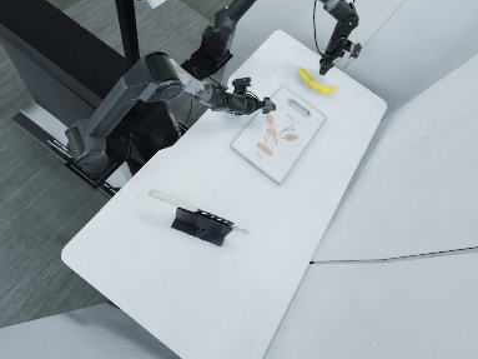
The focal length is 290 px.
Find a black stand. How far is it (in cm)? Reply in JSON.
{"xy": [212, 235], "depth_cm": 86.4}
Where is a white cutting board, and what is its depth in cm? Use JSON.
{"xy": [282, 130], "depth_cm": 107.2}
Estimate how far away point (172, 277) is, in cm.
79.9
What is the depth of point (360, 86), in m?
1.275
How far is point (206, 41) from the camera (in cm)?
108.0
